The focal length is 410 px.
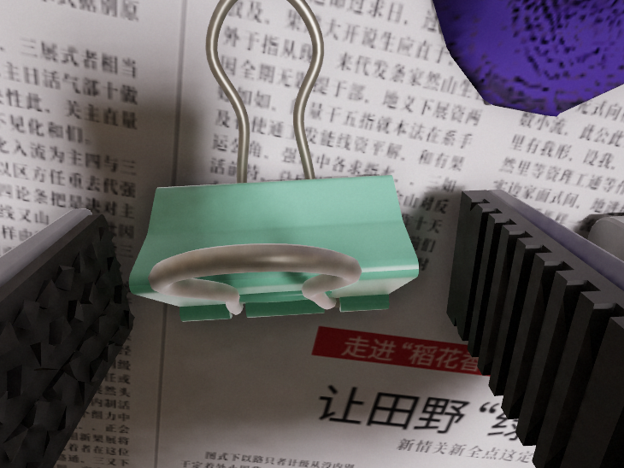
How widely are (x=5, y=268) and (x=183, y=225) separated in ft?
0.08

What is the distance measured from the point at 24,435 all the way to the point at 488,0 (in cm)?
7.7

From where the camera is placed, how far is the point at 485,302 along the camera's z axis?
61mm

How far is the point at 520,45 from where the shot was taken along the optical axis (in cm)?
6.3

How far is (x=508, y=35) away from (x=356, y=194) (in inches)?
1.28

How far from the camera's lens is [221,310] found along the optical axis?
0.257 feet

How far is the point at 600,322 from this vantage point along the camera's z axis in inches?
1.49

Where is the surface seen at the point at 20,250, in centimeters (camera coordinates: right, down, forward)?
(-3.7, 0.2, 5.1)

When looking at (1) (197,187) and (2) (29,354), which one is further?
(1) (197,187)

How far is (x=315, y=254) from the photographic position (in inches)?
1.13

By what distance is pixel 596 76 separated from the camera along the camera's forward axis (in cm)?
6.6

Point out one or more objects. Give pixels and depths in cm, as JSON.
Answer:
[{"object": "green binder clip", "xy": [203, 236], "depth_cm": 6.3}]

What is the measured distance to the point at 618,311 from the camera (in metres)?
0.04

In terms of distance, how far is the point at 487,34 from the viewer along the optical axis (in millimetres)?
60

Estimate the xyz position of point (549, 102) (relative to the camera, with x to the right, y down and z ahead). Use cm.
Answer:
(3.9, -2.2, 6.8)

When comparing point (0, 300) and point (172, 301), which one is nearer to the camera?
point (0, 300)

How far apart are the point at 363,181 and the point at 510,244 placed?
0.03 m
